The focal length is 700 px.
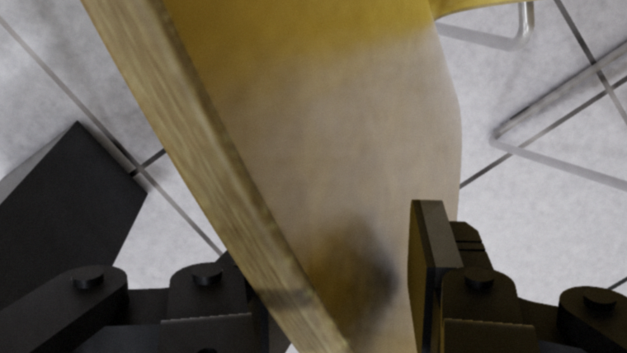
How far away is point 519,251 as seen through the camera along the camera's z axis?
3.480ft

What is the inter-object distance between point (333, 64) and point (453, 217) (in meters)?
0.113

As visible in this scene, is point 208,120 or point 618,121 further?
point 618,121

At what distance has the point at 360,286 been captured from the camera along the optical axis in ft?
0.433

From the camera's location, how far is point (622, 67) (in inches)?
37.04

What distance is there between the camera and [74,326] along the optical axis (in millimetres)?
104

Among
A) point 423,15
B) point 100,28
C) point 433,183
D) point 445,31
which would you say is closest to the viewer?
point 100,28

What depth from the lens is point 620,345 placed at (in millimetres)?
96

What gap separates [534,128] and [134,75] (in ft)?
3.139

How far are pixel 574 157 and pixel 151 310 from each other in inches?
38.23

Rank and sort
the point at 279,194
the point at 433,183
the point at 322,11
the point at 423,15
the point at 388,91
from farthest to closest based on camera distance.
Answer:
the point at 423,15 > the point at 433,183 > the point at 388,91 > the point at 322,11 > the point at 279,194

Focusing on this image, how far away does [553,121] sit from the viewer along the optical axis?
973mm

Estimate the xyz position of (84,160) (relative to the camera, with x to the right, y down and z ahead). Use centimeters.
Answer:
(-29.7, -2.1, 92.4)

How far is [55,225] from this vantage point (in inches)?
31.18

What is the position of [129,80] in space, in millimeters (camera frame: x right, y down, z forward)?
(-22, -11, 84)

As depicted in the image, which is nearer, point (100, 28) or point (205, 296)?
point (100, 28)

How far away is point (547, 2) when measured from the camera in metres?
0.905

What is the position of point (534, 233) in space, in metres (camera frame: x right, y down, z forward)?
(0.337, 0.088, 1.048)

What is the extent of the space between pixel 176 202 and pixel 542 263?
22.28 inches

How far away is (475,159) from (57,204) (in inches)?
22.05

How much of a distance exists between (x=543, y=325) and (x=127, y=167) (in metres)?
0.940

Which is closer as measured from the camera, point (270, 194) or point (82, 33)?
point (270, 194)

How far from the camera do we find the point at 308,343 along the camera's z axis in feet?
0.376
